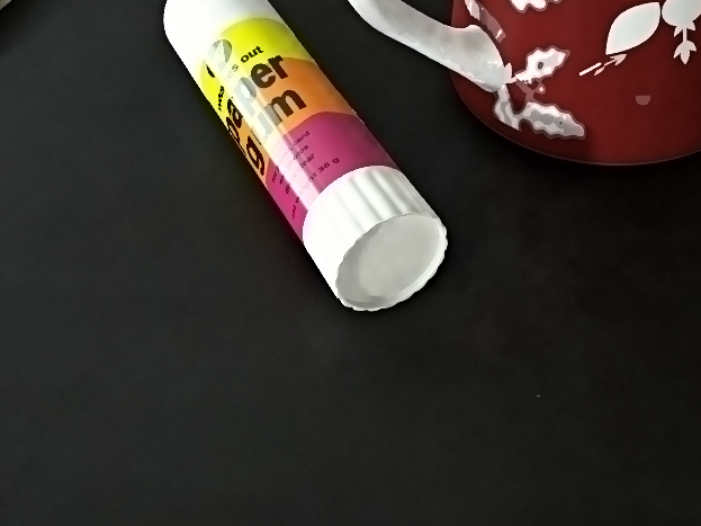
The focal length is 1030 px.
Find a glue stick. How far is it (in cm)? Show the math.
Location: (298, 162)
Edge pixels: (272, 197), (365, 127)
Apparent size = sqrt((365 - 272)^2 + (197 - 127)^2) = 116 px
True size: about 2.9 cm
Depth = focal length * true size / apparent size = 1030 * 2.9 / 116 = 25.8 cm
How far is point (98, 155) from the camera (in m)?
0.29
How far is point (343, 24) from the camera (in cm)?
32.5
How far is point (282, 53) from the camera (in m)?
0.27
